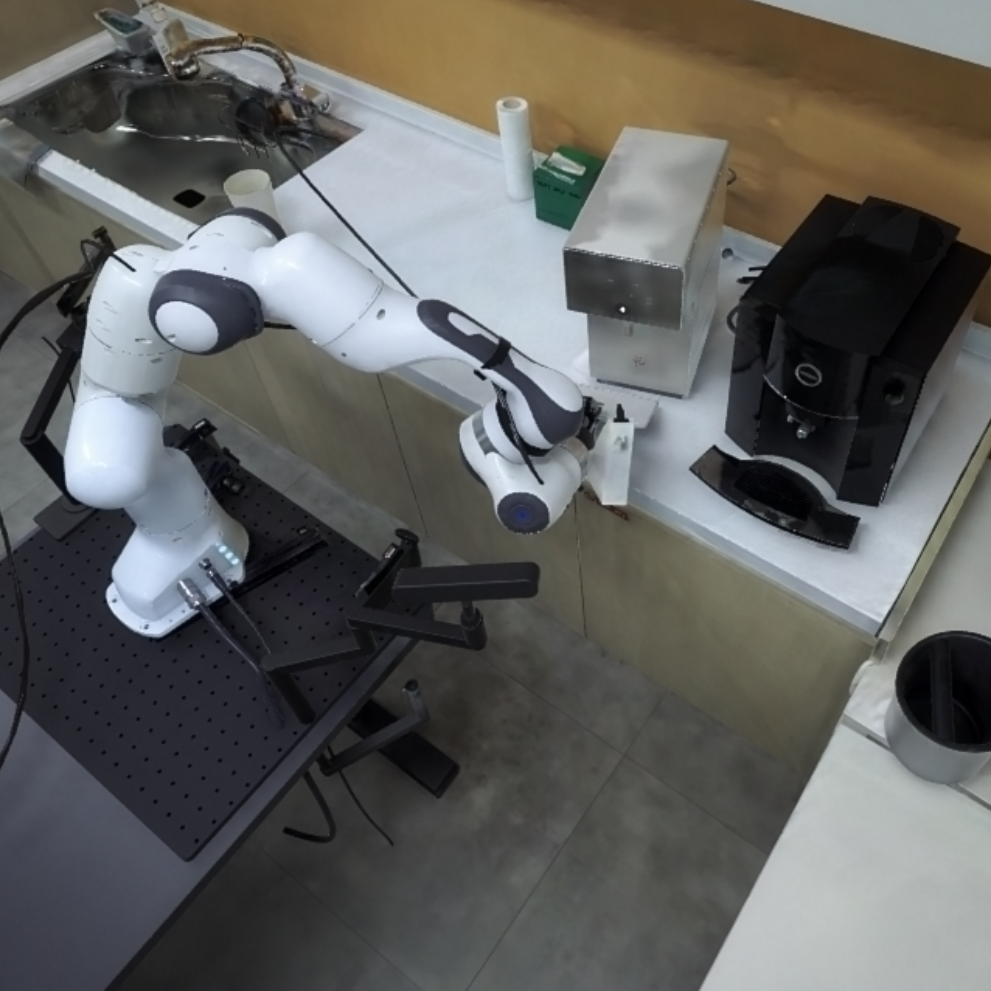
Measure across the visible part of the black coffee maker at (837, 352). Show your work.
Physical size ≈ 43.6 cm
Edge pixels: (785, 457), (911, 206)
Size in pixels = √((911 - 785)² + (457 - 206)²) = 281 px
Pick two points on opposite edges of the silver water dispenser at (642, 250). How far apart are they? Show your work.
Physical size ≈ 43.6 cm
Edge pixels: (623, 388), (659, 130)
Size in pixels = √((659 - 623)² + (388 - 130)²) = 260 px
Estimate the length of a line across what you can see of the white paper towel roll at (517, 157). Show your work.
Physical size ≈ 22.3 cm
Edge pixels: (510, 96), (523, 201)
Size in pixels = √((523 - 510)² + (201 - 96)²) = 106 px
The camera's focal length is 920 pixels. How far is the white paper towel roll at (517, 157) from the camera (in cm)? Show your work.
Depth = focal length · physical size / size in pixels = 920 · 22.3 / 106 = 193.5 cm
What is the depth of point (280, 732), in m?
1.342
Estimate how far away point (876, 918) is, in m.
1.185
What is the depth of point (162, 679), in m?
1.397
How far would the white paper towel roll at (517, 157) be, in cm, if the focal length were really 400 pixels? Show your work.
Depth = focal length · physical size / size in pixels = 400 · 22.3 / 106 = 84.2 cm
